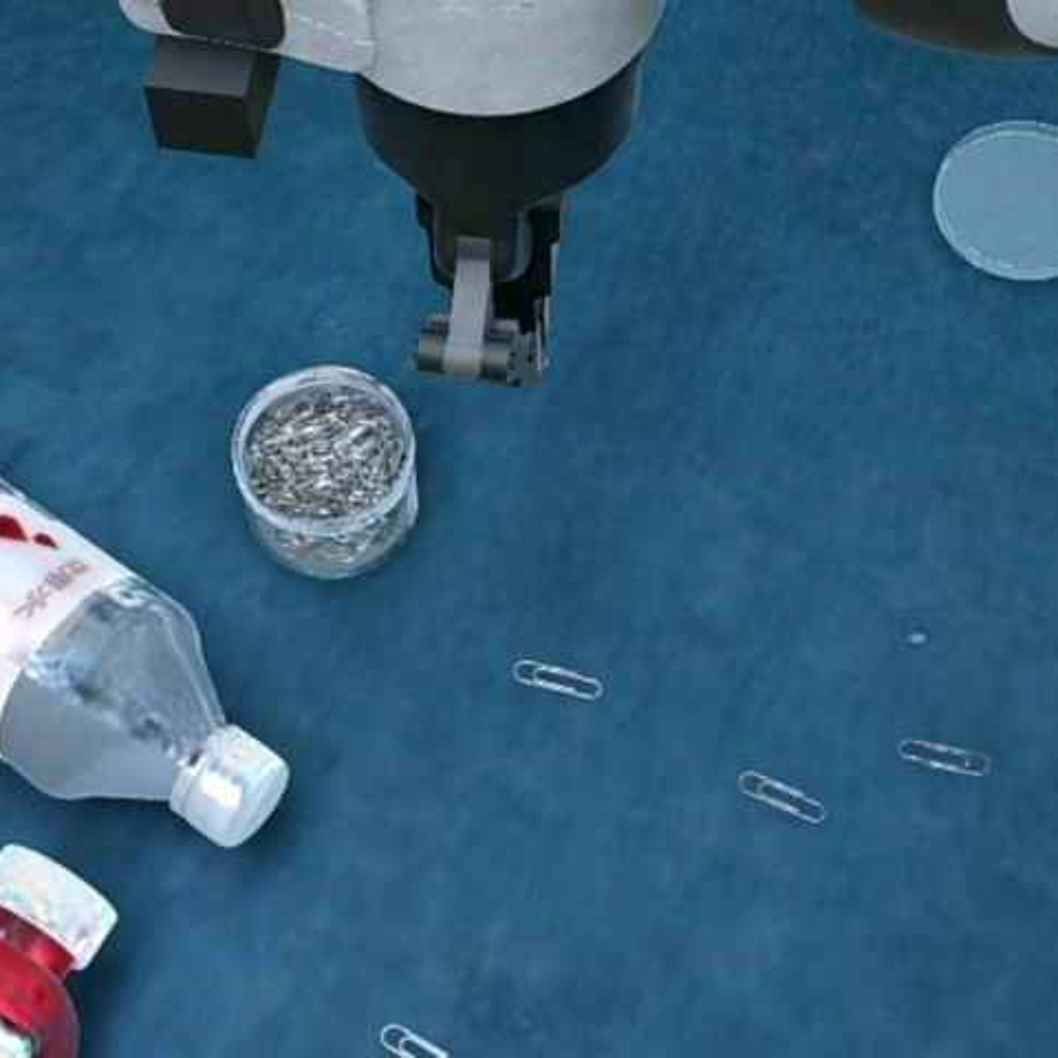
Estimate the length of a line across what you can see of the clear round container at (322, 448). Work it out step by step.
Actual size ≈ 6.8 cm
Endpoints: (303, 370), (354, 574)
Apparent size = √((354 − 303)² + (574 − 370)²) = 210 px
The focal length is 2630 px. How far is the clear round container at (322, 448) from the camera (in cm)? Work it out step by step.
Distance = focal length × actual size ÷ apparent size = 2630 × 6.8 ÷ 210 = 85.2 cm
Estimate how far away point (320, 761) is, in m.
0.83
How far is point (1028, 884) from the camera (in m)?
0.80
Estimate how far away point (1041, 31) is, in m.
0.53
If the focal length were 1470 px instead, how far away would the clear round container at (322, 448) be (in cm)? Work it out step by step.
Distance = focal length × actual size ÷ apparent size = 1470 × 6.8 ÷ 210 = 47.6 cm
